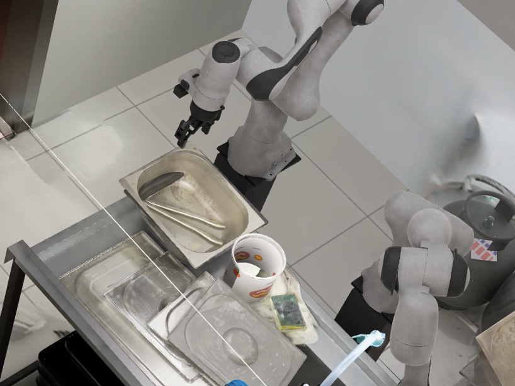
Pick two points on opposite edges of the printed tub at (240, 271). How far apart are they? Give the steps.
Real span ~ 14.3 cm
Opposite edges: (231, 251), (275, 280)
Span in pixels = sqrt((275 - 231)**2 + (280 - 251)**2) = 53 px
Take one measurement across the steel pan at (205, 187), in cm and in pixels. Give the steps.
Real span ~ 32.3 cm
Opposite edges: (154, 160), (230, 246)
Span in pixels = sqrt((230 - 154)**2 + (246 - 160)**2) = 115 px
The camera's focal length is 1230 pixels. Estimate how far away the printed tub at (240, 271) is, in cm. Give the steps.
Depth = focal length * real span / span in pixels = 1230 * 14.3 / 53 = 331.9 cm
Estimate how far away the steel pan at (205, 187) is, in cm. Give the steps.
Depth = focal length * real span / span in pixels = 1230 * 32.3 / 115 = 345.5 cm
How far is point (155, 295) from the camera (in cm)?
321.5
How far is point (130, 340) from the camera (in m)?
3.110
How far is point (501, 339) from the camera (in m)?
3.356
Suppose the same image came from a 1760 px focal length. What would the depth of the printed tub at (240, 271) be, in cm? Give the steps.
Depth = focal length * real span / span in pixels = 1760 * 14.3 / 53 = 474.9 cm
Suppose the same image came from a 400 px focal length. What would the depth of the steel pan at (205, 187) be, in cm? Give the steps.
Depth = focal length * real span / span in pixels = 400 * 32.3 / 115 = 112.3 cm
